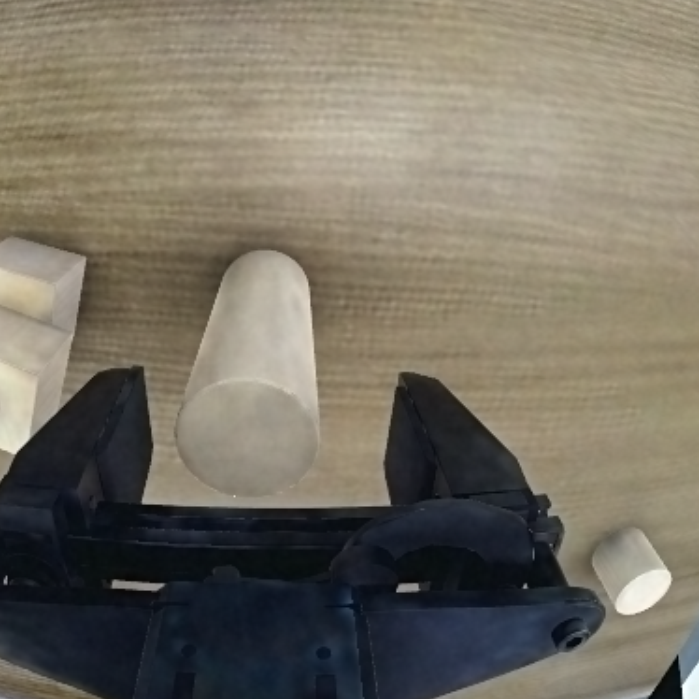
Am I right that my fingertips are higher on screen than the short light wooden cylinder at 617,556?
Yes
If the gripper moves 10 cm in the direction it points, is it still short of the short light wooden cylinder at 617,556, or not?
No
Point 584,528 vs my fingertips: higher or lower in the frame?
Lower
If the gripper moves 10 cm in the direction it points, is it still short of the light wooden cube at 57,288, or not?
No
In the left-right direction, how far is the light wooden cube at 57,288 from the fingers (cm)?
Left: 6.4 cm
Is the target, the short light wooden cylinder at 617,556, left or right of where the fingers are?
Right
